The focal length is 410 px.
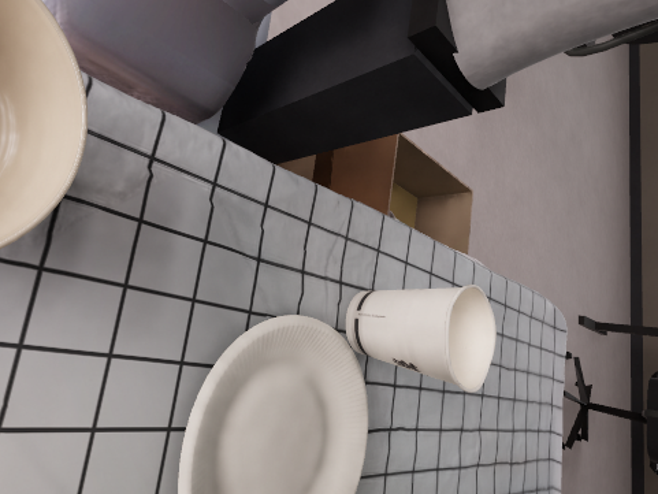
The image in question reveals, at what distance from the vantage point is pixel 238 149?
273mm

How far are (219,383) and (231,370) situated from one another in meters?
0.012

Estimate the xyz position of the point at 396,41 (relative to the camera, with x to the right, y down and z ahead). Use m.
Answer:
(0.057, -0.226, 0.495)

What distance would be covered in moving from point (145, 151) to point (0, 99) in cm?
8.1

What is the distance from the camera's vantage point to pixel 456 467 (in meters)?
0.509

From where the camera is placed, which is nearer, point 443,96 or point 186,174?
point 186,174

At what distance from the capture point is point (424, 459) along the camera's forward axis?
1.504ft

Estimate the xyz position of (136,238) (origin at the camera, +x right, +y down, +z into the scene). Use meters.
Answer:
(-0.110, -0.004, 0.210)

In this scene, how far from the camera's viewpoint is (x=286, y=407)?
0.978 ft

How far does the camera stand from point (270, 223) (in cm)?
29.6

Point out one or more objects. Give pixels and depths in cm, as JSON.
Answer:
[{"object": "white paper cup", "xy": [390, 331], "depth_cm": 33.6}, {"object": "white plate", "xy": [266, 411], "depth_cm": 28.2}]

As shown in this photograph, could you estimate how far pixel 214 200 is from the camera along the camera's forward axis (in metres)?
0.255

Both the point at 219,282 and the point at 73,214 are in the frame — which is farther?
the point at 219,282

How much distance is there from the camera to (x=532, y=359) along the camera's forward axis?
0.707 m

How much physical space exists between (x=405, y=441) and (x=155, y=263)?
31.2 cm

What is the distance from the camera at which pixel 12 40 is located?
134mm

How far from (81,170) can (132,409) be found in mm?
134

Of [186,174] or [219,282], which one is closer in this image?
[186,174]
